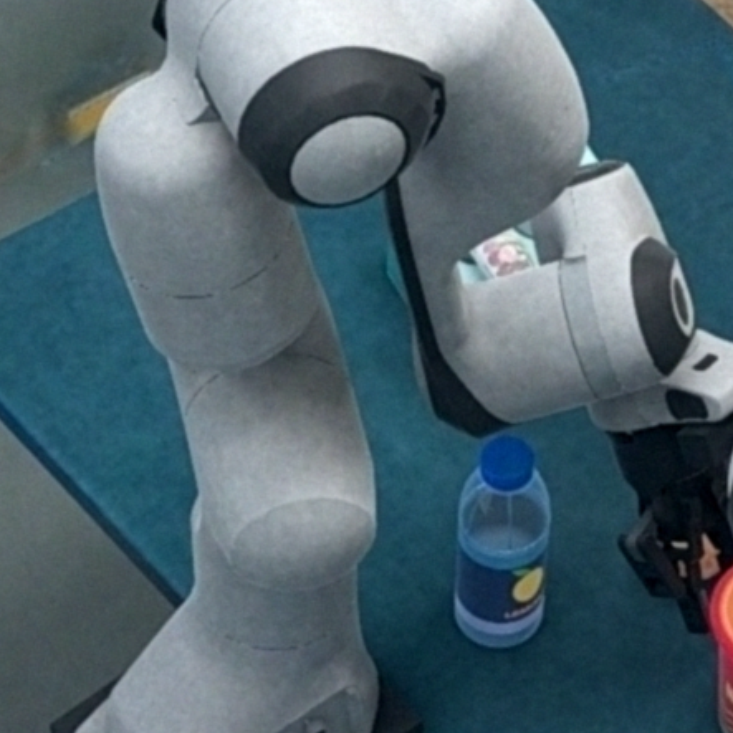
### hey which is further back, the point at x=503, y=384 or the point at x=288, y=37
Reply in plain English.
As for the point at x=503, y=384 and the point at x=288, y=37, the farther away is the point at x=503, y=384.

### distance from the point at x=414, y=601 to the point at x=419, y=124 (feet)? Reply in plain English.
The segment joining the point at x=414, y=601 and the point at x=419, y=124 has a length of 2 feet.

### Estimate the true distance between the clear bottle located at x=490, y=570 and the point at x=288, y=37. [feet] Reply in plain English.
The straight-line distance between the clear bottle located at x=490, y=570 and the point at x=288, y=37 is 2 feet.

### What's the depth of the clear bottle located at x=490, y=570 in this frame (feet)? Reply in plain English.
From the look of it, the clear bottle located at x=490, y=570 is 8 feet from the camera.

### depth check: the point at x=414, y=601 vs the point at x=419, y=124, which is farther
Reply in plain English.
Depth comparison of the point at x=414, y=601 and the point at x=419, y=124: the farther is the point at x=414, y=601.

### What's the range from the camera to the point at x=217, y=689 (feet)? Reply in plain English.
The photo places the point at x=217, y=689 at a depth of 8 feet.

